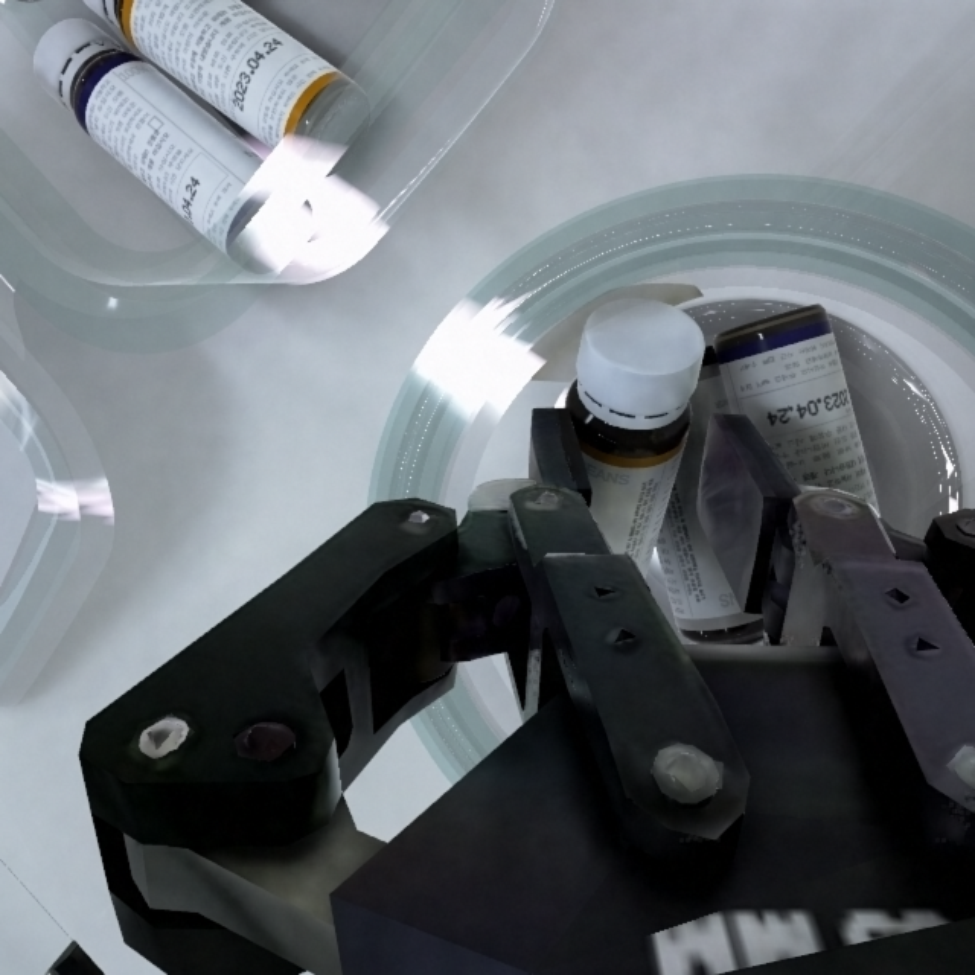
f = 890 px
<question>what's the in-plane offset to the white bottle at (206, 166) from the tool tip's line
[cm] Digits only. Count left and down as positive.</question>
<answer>[9.5, -4.6]</answer>
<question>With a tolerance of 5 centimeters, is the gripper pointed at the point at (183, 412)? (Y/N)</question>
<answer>N</answer>
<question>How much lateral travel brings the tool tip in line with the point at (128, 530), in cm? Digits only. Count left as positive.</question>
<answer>13.6</answer>
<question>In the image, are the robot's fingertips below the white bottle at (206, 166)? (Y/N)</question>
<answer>Y</answer>
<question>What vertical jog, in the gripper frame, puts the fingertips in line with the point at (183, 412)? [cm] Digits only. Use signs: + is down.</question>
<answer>2.2</answer>
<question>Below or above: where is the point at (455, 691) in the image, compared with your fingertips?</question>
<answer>below</answer>
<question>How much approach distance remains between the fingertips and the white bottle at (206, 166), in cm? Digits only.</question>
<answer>6.6</answer>
